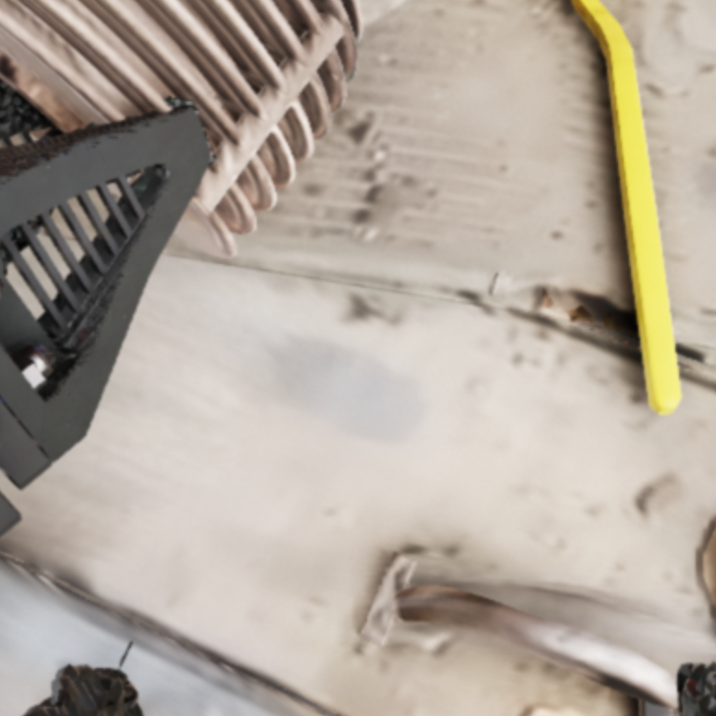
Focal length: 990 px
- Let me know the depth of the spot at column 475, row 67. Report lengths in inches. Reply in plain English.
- The camera is separated from the spot at column 475, row 67 by 12.6 inches.
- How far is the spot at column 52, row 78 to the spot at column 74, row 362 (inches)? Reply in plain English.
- The spot at column 52, row 78 and the spot at column 74, row 362 are 2.4 inches apart.
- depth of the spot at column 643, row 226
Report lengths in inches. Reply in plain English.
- Seen from the camera, the spot at column 643, row 226 lies at a depth of 11.3 inches.
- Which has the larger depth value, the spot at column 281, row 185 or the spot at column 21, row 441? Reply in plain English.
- Depth comparison of the spot at column 281, row 185 and the spot at column 21, row 441: the farther is the spot at column 281, row 185.
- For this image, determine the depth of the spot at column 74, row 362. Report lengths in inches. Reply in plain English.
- The camera depth at the spot at column 74, row 362 is 8.5 inches.
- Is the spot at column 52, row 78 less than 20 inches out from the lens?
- yes
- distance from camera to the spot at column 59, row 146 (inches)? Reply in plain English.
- The distance between the lens and the spot at column 59, row 146 is 8.0 inches.
